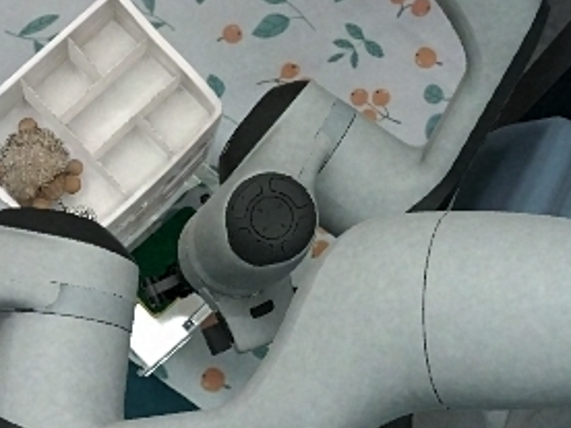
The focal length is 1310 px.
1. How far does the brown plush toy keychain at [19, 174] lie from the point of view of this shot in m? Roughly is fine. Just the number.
1.17
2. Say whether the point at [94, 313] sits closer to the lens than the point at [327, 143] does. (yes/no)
Yes.
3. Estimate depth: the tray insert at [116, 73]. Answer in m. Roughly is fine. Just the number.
1.23
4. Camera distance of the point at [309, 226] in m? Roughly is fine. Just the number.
0.99
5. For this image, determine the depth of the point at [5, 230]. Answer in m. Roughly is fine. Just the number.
0.80
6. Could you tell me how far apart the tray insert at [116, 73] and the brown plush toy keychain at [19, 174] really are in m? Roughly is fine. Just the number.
0.14
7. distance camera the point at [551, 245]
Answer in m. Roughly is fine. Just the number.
0.68
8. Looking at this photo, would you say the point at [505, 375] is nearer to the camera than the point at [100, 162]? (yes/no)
Yes.
